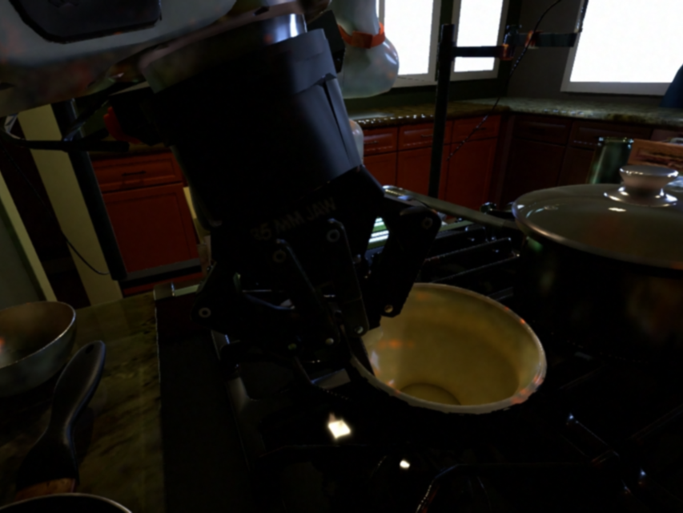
From where the picture was taken, the small steel bowl @ 40,340 is about 42.6 cm away.
The depth of the stovetop grate @ 339,384 is 34.0 cm.
Looking through the camera, the dark frying pan @ 58,475 is about 26.1 cm away.
From the camera's viewpoint, the closer of the spot at pixel 82,94 and the spot at pixel 232,326 is the spot at pixel 82,94.
Along the camera's viewing axis, the glass lid @ 575,214 is 31.5 cm out.
